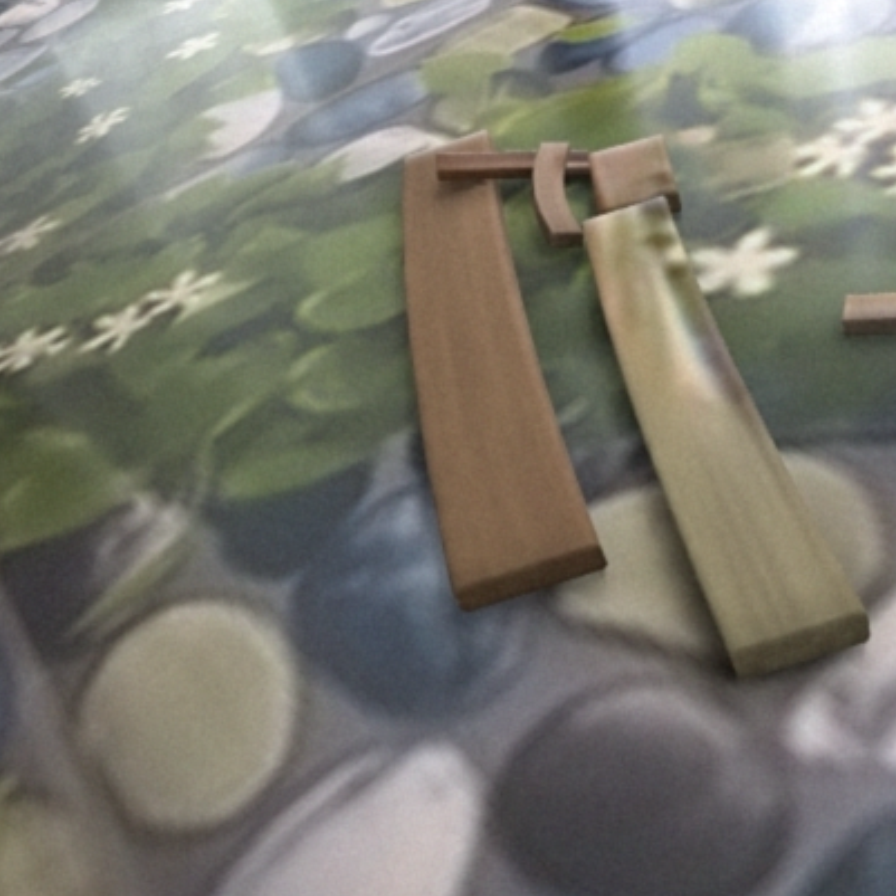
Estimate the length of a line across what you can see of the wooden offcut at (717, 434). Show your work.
Physical size: about 1.9 cm
Edge pixels: (652, 463), (759, 417)
Apparent size = sqrt((759 - 652)^2 + (463 - 417)^2) = 116 px
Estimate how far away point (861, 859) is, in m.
0.13
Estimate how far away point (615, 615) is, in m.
0.17
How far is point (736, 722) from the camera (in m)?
0.15
